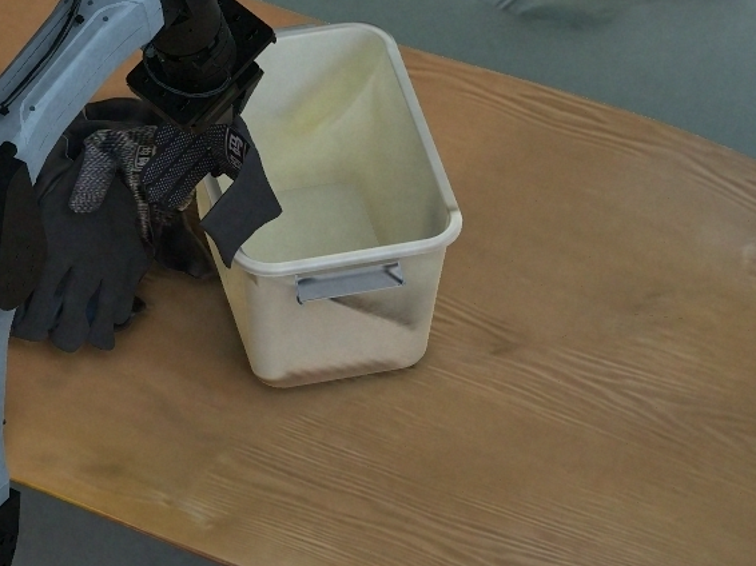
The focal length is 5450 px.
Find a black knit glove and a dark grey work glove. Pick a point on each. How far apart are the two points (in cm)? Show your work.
Black knit glove: at (234, 219), depth: about 418.1 cm
Dark grey work glove: at (86, 242), depth: about 435.5 cm
Offset across the image: about 12.5 cm
Depth offset = 435.5 - 418.1 = 17.4 cm
Straight-line distance = sqrt(offset across the image^2 + depth offset^2) = sqrt(12.5^2 + 17.4^2) = 21.4 cm
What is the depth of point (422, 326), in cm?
431.0
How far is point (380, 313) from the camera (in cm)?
428.1
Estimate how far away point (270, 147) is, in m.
4.465
